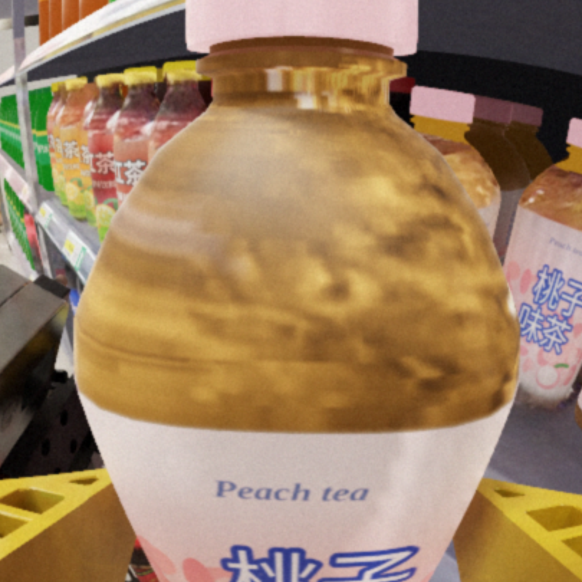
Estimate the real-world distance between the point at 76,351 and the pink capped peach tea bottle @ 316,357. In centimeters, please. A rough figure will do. 4 centimeters or so.
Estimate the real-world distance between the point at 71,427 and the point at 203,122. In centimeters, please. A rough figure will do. 13 centimeters or so.
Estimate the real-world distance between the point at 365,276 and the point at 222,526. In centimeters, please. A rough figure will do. 5 centimeters or so.
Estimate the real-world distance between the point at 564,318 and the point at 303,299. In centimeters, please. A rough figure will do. 27 centimeters or so.
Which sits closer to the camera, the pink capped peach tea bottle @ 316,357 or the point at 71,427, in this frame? The pink capped peach tea bottle @ 316,357 is closer.
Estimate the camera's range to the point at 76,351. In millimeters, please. The depth is 60 millimeters.
